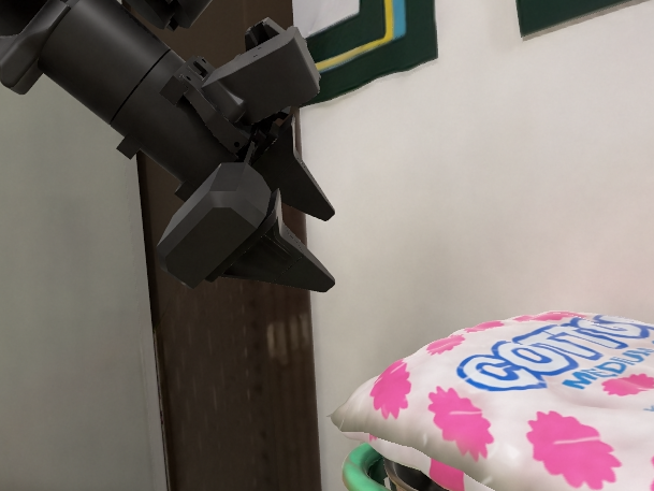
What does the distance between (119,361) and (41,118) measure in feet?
1.311

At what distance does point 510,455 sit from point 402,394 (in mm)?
59

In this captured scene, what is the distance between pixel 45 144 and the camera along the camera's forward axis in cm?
77.7

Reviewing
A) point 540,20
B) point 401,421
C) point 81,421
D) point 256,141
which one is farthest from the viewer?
point 81,421

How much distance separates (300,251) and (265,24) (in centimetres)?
13.5

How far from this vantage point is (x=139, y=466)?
0.864m

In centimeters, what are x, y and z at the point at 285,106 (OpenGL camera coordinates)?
(-2.3, 7.5, -28.3)

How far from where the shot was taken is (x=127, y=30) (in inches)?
10.80

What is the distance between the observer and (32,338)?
0.761 metres

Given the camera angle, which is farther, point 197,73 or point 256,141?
point 256,141

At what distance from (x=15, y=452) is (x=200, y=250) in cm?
70.5

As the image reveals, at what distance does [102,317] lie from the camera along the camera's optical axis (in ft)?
2.715

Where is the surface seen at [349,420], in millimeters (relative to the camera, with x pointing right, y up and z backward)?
(11, -88, -260)

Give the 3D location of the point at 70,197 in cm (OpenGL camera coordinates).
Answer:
(-40.1, 7.5, -79.9)

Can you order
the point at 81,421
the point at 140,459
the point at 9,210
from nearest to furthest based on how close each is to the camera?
1. the point at 9,210
2. the point at 81,421
3. the point at 140,459

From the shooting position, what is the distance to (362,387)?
0.277 metres

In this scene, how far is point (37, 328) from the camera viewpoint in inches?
30.12

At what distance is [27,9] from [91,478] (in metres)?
0.765

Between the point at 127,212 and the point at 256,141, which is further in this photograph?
the point at 127,212

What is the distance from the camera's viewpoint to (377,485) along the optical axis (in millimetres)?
288

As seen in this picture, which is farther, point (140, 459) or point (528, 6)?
point (140, 459)

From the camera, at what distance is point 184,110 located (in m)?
0.286

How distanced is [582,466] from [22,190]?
2.647 ft
